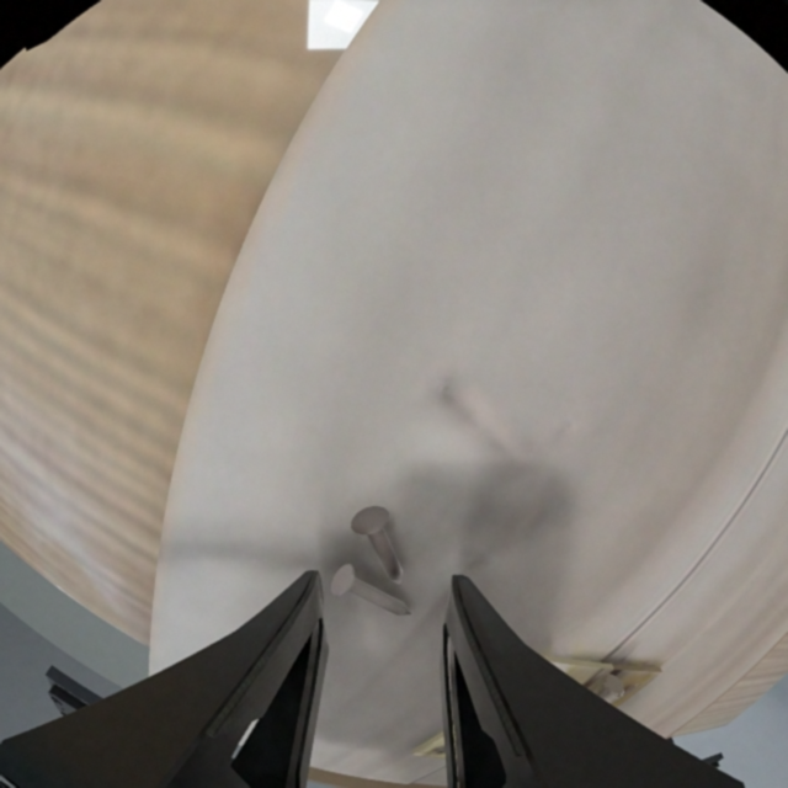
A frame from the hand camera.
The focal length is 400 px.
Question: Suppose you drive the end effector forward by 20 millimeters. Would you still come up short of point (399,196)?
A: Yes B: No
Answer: B

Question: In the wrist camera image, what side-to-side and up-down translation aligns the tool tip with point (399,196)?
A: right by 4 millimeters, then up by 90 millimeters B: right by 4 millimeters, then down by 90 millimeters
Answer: A

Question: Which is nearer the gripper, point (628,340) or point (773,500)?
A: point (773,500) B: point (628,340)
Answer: B

